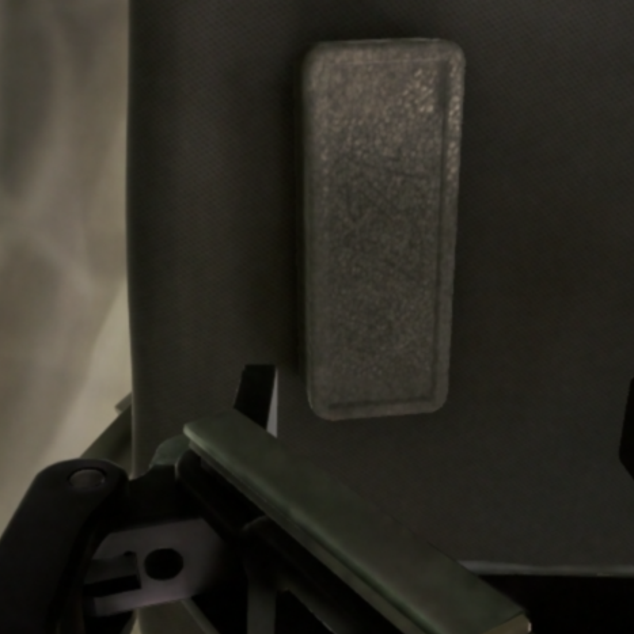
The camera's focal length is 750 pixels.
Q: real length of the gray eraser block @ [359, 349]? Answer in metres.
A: 0.126m
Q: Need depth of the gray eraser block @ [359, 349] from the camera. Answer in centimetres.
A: 25.7cm
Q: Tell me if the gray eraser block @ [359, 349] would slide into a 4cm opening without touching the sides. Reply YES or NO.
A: NO
